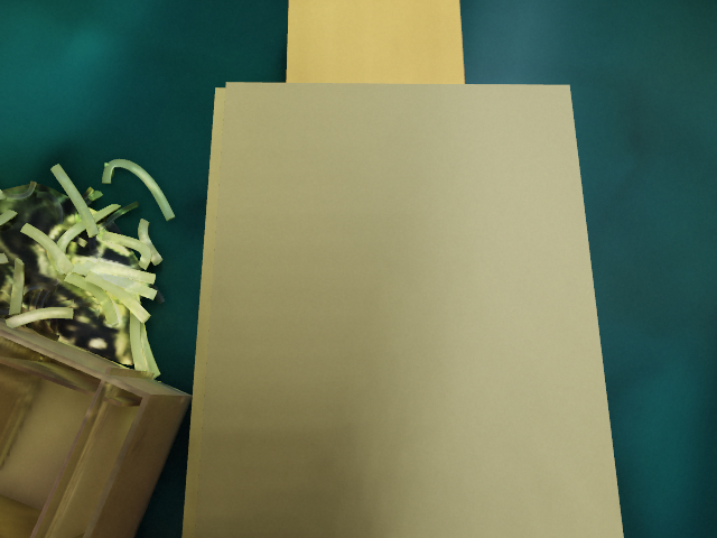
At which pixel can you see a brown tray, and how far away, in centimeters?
[146,467], 28.4 centimeters

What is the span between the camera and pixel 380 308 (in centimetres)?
7.0

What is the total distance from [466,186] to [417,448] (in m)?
0.037

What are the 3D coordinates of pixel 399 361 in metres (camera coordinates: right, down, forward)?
(0.005, 0.012, 0.068)

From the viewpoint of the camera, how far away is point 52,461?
0.312m

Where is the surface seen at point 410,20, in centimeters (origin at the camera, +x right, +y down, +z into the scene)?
(3.3, -15.9, 32.5)

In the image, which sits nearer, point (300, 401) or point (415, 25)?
point (300, 401)

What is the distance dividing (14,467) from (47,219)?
159 millimetres

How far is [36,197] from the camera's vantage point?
0.351m

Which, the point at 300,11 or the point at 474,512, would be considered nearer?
the point at 474,512

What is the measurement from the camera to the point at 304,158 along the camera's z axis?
0.075m

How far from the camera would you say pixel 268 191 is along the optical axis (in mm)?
74

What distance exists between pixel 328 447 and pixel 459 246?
3.3 centimetres

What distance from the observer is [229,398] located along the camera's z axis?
0.067 meters

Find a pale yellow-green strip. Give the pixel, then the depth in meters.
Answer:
[168, 211], 0.353 meters

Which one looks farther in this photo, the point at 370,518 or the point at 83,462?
the point at 83,462

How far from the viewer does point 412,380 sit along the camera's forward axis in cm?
6.8

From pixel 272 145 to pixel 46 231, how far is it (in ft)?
1.071

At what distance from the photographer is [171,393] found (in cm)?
29.2
